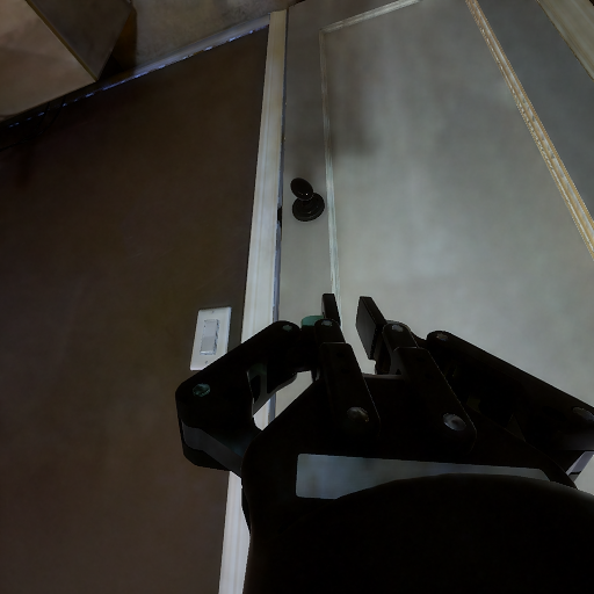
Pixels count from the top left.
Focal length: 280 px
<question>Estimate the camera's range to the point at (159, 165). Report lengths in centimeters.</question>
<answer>80.6 cm.</answer>
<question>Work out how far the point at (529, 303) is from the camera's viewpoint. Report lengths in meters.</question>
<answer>0.405 m.</answer>
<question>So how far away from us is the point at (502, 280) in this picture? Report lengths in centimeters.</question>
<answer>42.7 cm.</answer>
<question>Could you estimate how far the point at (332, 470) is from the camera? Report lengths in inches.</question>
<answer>2.5 in.</answer>
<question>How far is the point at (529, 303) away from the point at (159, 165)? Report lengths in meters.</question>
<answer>0.930 m.</answer>
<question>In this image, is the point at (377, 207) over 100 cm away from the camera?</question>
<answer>No.</answer>
